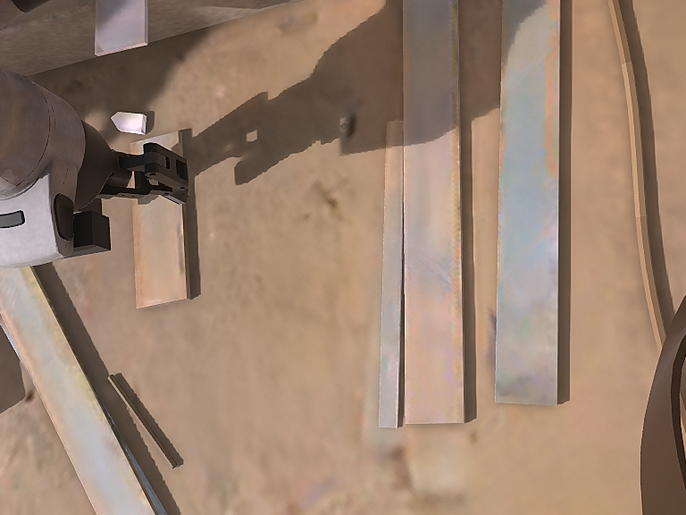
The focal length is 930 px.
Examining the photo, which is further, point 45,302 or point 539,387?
point 45,302

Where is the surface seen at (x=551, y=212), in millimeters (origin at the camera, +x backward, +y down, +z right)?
(-754, -36, 168)

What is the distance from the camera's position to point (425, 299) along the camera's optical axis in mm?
770

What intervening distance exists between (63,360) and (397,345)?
313 mm

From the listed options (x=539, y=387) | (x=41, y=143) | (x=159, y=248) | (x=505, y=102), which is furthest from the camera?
(x=159, y=248)

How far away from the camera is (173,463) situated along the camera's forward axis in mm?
808

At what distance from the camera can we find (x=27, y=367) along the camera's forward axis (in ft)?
2.82

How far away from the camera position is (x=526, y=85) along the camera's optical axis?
779 millimetres

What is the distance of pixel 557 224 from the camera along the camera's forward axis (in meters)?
0.75

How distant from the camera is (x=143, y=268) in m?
0.85

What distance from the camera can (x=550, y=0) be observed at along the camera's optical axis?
787 millimetres

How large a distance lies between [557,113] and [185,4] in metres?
0.34

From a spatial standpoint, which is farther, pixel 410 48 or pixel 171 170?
pixel 410 48

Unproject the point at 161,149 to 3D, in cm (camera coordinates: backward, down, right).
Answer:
(-73.0, -8.5, -14.4)

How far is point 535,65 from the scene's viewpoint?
780 millimetres

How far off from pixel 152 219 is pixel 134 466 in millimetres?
223

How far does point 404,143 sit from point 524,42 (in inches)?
5.16

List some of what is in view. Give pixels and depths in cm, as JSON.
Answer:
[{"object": "short flat offcut", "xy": [167, 239], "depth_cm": 84.7}, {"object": "narrow bar", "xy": [391, 180], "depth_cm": 80.2}, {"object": "tan cord", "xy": [645, 253], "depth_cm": 72.6}]
